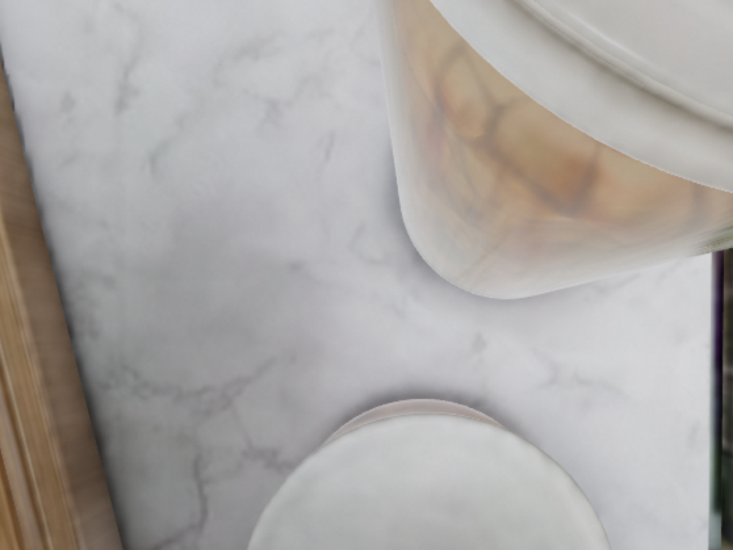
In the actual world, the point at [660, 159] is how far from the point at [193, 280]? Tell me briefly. ~18.9 cm
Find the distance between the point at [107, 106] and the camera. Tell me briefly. Roughly 21.0 cm from the viewpoint.
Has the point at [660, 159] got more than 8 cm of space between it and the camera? Nope.
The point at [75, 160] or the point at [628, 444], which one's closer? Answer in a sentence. That would be the point at [628, 444].
